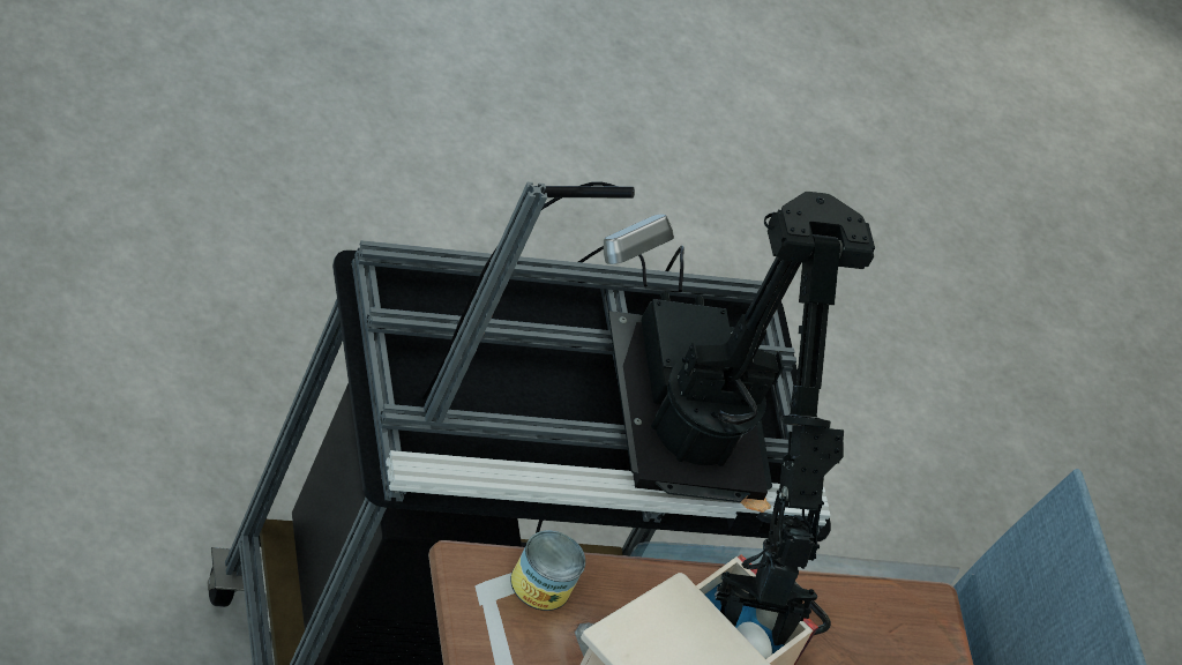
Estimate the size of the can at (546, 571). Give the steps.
Actual size ~ 8.2 cm
Edge pixels: (529, 606), (566, 534)
Apparent size = sqrt((566 - 529)**2 + (606 - 534)**2) = 81 px
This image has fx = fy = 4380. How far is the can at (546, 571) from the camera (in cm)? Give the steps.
Depth = focal length * actual size / apparent size = 4380 * 8.2 / 81 = 443.4 cm
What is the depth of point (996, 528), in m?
5.70
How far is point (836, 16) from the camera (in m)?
6.23
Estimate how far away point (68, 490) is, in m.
5.25
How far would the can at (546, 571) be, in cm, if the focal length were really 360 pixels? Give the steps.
Depth = focal length * actual size / apparent size = 360 * 8.2 / 81 = 36.4 cm
